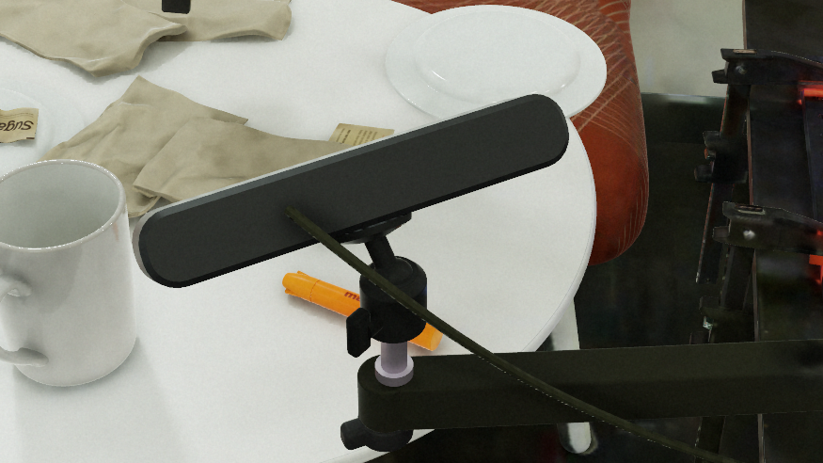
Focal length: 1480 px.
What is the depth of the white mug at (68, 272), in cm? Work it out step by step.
Actual span ≈ 14.4 cm
Edges: (68, 159), (68, 385)
Span in pixels = 385 - 159 = 226 px
Depth = focal length · actual span / span in pixels = 1480 · 14.4 / 226 = 94.3 cm
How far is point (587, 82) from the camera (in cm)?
124.7
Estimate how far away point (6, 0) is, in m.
1.31
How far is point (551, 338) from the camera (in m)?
1.81
